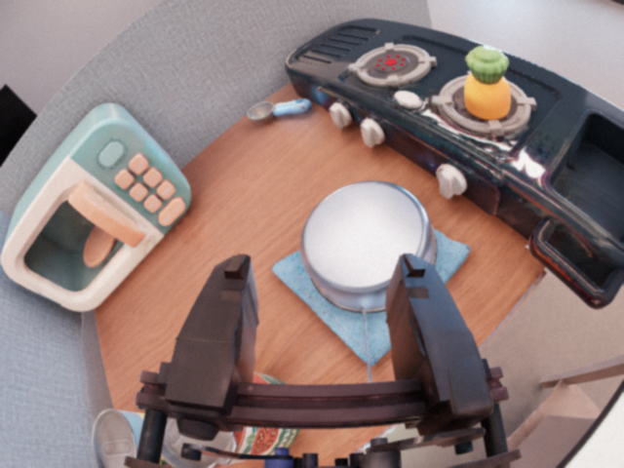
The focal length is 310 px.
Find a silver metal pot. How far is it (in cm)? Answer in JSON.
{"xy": [340, 262], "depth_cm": 19.7}
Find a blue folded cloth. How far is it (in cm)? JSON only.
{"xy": [292, 272], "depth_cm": 24.1}
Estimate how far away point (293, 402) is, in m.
0.069
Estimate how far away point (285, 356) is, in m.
0.217
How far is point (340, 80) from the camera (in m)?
0.295
